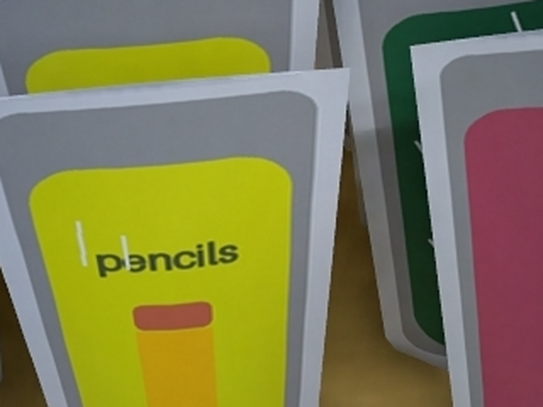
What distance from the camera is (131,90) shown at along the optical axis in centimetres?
39.5

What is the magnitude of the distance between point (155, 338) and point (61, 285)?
24 mm

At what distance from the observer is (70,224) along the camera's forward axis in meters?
0.41

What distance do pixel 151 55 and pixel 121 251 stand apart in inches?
1.95

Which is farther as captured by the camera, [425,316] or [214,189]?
[425,316]

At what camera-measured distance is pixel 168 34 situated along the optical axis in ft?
1.42

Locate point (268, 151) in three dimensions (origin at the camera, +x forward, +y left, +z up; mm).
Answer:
(403, 1, 11)

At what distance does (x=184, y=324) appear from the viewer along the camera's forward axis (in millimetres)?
424

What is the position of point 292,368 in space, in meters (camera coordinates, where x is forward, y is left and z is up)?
(0.439, -0.005, -0.039)

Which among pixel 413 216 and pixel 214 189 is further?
pixel 413 216

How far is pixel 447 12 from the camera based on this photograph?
44.1cm

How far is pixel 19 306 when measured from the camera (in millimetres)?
430

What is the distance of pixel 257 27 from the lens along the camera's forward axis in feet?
1.42

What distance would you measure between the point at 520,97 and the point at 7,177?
0.11 meters

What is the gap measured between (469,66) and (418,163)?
0.189 ft

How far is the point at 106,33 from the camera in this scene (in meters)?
0.43
